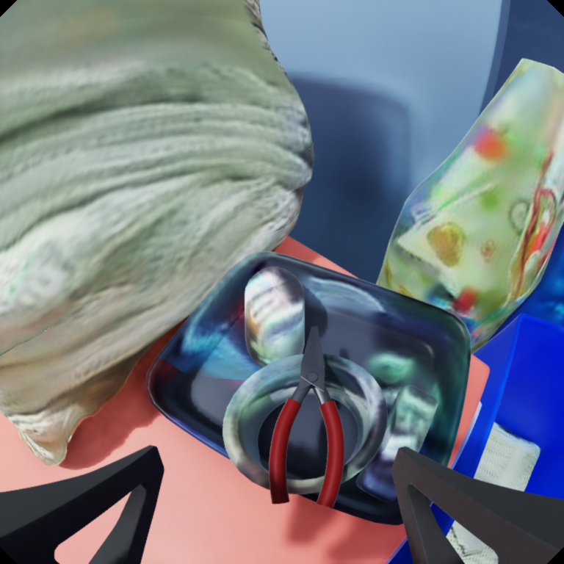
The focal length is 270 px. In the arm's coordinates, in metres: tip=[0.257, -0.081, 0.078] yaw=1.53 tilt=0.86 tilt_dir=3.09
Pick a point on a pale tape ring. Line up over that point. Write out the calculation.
Pale tape ring: at (272, 386)
Going straight down, the gripper lands at: (277, 469)
Gap right in the picture ~ -0.003 m
Gap up in the picture ~ 0.055 m
Picture right, in the arm's axes = (cos(yaw), sin(yaw)) = (cos(1.53), sin(1.53)) = (0.041, 0.999)
Picture up, in the arm's axes = (-sin(yaw), cos(yaw)) = (-0.999, 0.041)
Move = gap right * picture right + gap up * picture up = -0.003 * (0.041, 0.999) + 0.055 * (-0.999, 0.041) = (-0.055, -0.001) m
Goal = tip + move = (0.257, -0.081) + (-0.055, -0.001) = (0.202, -0.082) m
Length of the move = sqrt((-0.055)**2 + (-0.001)**2) = 0.055 m
Lined up to begin with (within 0.02 m)? 0.055 >= 0.02, so no
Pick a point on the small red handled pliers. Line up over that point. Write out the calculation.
Small red handled pliers: at (313, 367)
Going straight down, the gripper lands at: (277, 469)
Gap right in the picture ~ 0.021 m
Gap up in the picture ~ 0.058 m
Picture right, in the arm's axes = (cos(yaw), sin(yaw)) = (cos(1.53), sin(1.53)) = (0.041, 0.999)
Picture up, in the arm's axes = (-sin(yaw), cos(yaw)) = (-0.999, 0.041)
Move = gap right * picture right + gap up * picture up = 0.021 * (0.041, 0.999) + 0.058 * (-0.999, 0.041) = (-0.057, 0.023) m
Goal = tip + move = (0.257, -0.081) + (-0.057, 0.023) = (0.200, -0.058) m
Length of the move = sqrt((-0.057)**2 + 0.023**2) = 0.061 m
Lined up to begin with (within 0.02 m)? 0.061 >= 0.02, so no
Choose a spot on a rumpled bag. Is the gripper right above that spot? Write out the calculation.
Rumpled bag: at (74, 188)
Going straight down, the gripper lands at: (277, 469)
Gap right in the picture ~ -0.116 m
Gap up in the picture ~ 0.112 m
Picture right, in the arm's axes = (cos(yaw), sin(yaw)) = (cos(1.53), sin(1.53)) = (0.041, 0.999)
Picture up, in the arm's axes = (-sin(yaw), cos(yaw)) = (-0.999, 0.041)
Move = gap right * picture right + gap up * picture up = -0.116 * (0.041, 0.999) + 0.112 * (-0.999, 0.041) = (-0.117, -0.111) m
Goal = tip + move = (0.257, -0.081) + (-0.117, -0.111) = (0.140, -0.192) m
Length of the move = sqrt((-0.117)**2 + (-0.111)**2) = 0.161 m
Lined up (within 0.02 m)? 0.161 >= 0.02, so no
